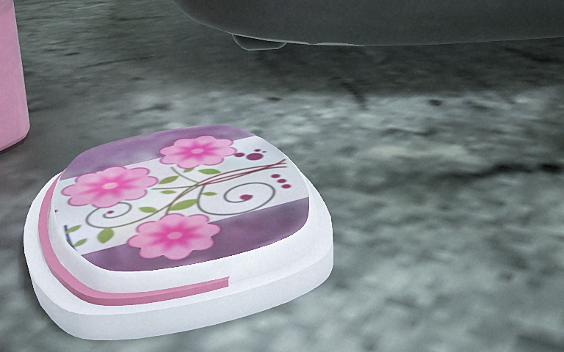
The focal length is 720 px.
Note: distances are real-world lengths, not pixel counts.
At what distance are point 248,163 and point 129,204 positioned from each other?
0.070 m

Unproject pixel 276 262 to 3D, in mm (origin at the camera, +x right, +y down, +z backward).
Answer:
(-2, 38, -318)

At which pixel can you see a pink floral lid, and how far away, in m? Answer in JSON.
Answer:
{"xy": [158, 237], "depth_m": 0.328}

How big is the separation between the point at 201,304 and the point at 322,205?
3.66 inches

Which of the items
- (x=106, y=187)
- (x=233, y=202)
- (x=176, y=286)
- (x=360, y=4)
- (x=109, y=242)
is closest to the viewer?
(x=176, y=286)

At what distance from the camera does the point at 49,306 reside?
31.8cm

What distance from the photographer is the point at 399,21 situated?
502 mm

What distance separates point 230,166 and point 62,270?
0.359 feet

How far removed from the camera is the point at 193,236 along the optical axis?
1.072 ft

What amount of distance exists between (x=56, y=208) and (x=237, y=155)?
0.102 metres

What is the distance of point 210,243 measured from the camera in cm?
32.1

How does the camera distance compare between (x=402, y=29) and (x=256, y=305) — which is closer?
(x=256, y=305)

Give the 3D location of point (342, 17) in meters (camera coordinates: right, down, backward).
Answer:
(0.042, -0.111, -0.507)

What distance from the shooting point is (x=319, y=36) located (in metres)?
0.526

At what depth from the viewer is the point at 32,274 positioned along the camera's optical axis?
13.03 inches

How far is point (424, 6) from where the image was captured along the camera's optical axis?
492 millimetres

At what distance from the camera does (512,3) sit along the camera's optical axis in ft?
1.603

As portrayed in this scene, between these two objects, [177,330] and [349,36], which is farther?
[349,36]
